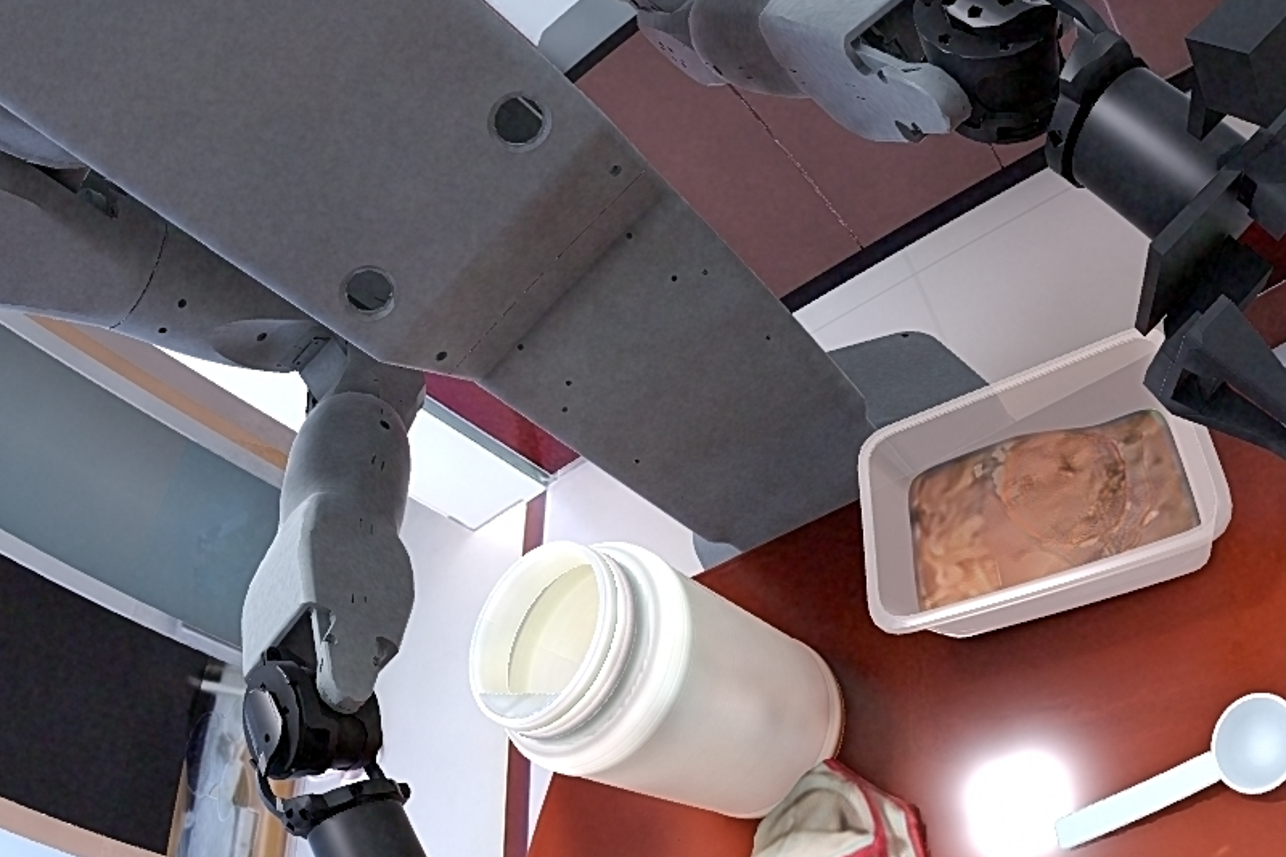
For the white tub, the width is 4.4 in.
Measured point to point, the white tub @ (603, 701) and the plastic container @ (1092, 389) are 12.1 in apart.
